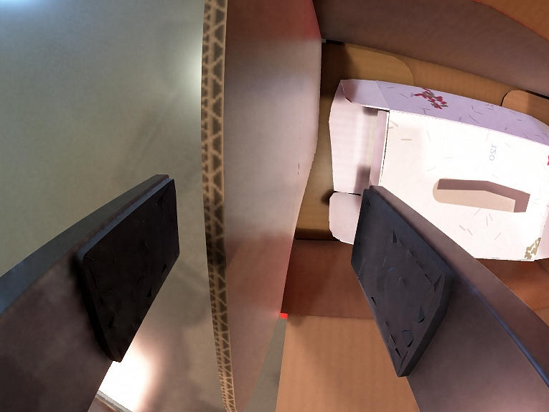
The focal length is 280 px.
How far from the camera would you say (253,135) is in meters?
0.07

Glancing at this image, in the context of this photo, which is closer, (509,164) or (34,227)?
(509,164)

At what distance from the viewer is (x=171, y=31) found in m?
0.24

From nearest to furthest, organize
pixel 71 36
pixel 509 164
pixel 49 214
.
pixel 509 164 → pixel 71 36 → pixel 49 214

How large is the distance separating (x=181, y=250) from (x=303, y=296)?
0.590 ft

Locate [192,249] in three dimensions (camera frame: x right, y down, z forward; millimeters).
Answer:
(-98, 52, 329)

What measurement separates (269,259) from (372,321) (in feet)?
0.40

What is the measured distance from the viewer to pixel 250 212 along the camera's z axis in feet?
0.26

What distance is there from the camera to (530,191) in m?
0.19

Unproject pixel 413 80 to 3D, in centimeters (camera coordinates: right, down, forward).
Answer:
(13.3, -12.0, 23.2)

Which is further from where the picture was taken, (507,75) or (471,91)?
(471,91)

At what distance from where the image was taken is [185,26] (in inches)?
9.48

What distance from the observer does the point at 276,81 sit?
0.09 metres

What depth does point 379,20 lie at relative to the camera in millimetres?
165

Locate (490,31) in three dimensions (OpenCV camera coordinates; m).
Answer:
(0.149, -0.120, 0.130)

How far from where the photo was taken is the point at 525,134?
18.4 cm

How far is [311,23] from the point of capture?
0.15m

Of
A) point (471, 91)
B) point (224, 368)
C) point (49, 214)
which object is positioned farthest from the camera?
point (49, 214)

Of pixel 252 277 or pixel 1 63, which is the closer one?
pixel 252 277

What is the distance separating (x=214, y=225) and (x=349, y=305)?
0.568ft

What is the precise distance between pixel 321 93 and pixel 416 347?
239mm

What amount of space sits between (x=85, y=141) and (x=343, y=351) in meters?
0.36

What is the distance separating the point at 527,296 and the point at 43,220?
642 mm
